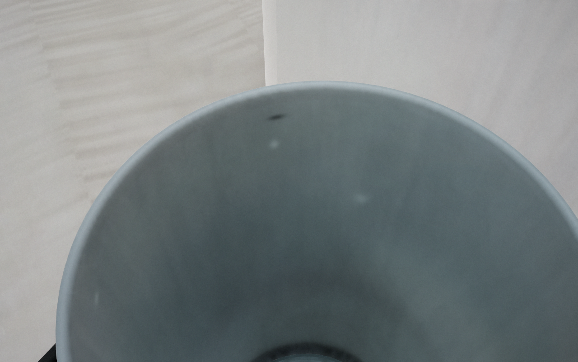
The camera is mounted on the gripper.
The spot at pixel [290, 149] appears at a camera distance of 0.111m.
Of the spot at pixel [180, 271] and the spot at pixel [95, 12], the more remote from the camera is the spot at pixel [95, 12].
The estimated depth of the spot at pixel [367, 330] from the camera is 0.163m.
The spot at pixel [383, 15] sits 0.196m from the camera.
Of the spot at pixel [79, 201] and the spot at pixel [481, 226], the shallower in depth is the spot at pixel [481, 226].
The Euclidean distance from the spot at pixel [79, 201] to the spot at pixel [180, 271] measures 0.213m.
